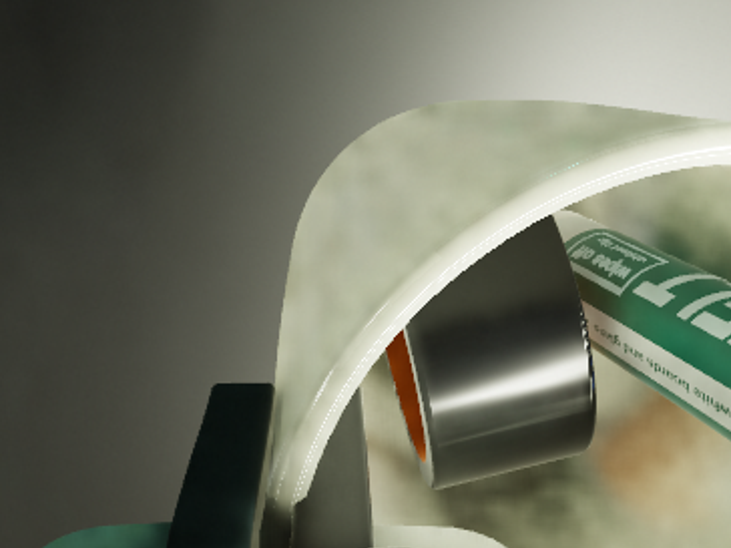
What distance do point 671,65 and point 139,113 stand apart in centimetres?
17.4

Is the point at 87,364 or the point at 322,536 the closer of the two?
the point at 322,536

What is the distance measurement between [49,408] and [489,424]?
0.245 metres

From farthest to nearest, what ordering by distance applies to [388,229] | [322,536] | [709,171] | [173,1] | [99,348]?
[99,348]
[173,1]
[709,171]
[388,229]
[322,536]

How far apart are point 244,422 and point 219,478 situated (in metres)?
0.012

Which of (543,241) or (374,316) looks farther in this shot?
(543,241)

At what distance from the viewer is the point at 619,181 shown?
0.088m

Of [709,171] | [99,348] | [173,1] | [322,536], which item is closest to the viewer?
[322,536]

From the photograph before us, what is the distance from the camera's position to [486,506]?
0.577 feet

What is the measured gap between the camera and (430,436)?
0.152 meters

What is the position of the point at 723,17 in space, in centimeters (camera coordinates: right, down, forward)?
(11.7, -8.4, 35.9)

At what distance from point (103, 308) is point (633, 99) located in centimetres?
18.9

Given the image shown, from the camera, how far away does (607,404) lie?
18.7 cm

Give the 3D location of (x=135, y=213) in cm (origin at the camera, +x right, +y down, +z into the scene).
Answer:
(-7.4, -1.9, 35.0)

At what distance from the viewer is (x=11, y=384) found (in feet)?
1.178

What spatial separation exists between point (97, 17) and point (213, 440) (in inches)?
10.16

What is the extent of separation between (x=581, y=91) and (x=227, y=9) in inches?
4.65

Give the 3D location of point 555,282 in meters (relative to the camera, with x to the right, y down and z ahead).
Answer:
(0.026, 0.001, 0.150)

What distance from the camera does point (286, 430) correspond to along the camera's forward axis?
0.096m

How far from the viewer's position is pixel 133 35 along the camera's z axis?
0.335 metres

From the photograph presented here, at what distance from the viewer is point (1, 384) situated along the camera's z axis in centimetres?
35.9

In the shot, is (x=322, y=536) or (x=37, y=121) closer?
(x=322, y=536)

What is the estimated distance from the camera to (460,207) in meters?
0.094
